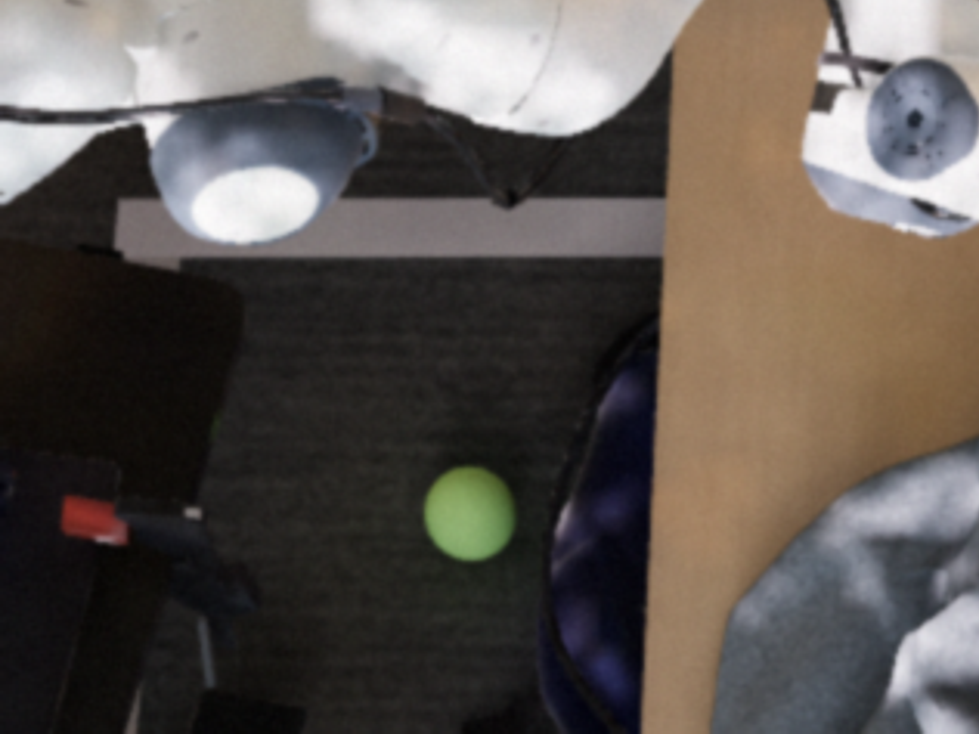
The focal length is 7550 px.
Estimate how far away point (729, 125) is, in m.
4.684
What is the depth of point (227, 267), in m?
5.480
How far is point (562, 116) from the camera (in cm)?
412.3
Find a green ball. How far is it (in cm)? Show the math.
Pixel: (475, 506)
Edge pixels: (437, 480), (504, 547)
Size in pixels = √((504 - 437)² + (547 - 480)²) = 95 px
Physical size ≈ 6.8 cm
Distance from the camera = focal length × physical size / size in pixels = 7550 × 6.8 / 95 = 540.4 cm
